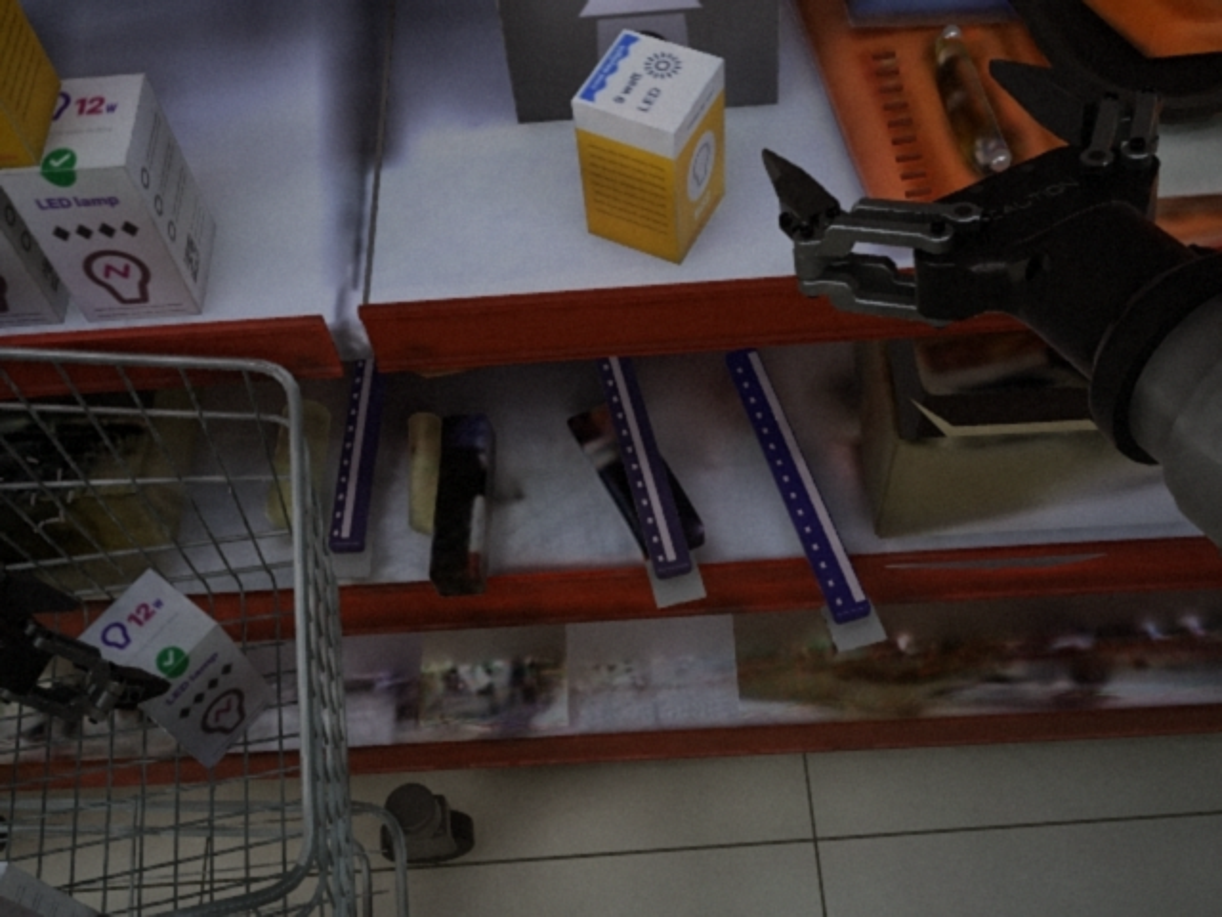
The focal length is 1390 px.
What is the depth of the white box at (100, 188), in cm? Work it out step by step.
Physical size ≈ 12.8 cm
Edge pixels: (58, 97), (160, 317)
Size in pixels = √((160 − 58)² + (317 − 97)²) = 242 px
Depth = focal length × physical size / size in pixels = 1390 × 12.8 / 242 = 73.5 cm
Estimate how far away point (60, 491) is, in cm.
102.0
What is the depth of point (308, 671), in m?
0.665
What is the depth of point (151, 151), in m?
0.712
